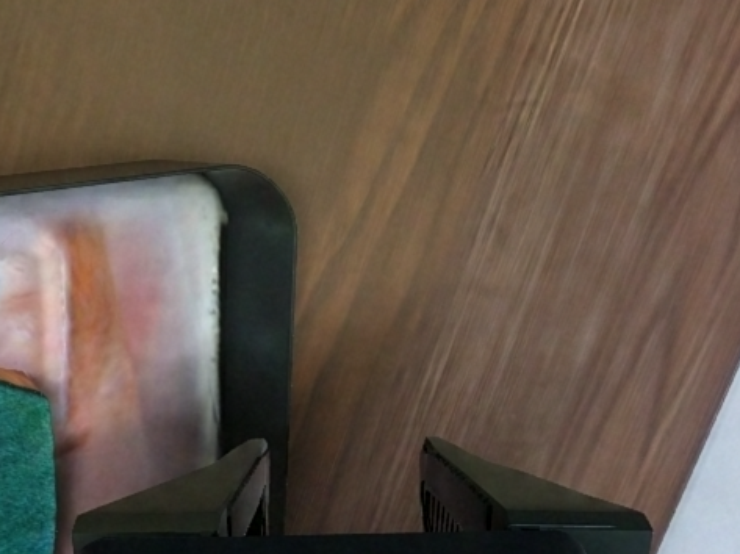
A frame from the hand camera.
Give me the side offset to the spot at pixel [276, 370], measured from the fingertips. It's 1.9 cm left.
How far must I translate sideways so my jaws align with the spot at pixel [313, 298]? 0.8 cm left, more or less.
Give me the depth of the spot at pixel [276, 370]. 26.3 cm.
How far forward until the jaws are level with the spot at pixel [313, 298]? Approximately 12.1 cm.
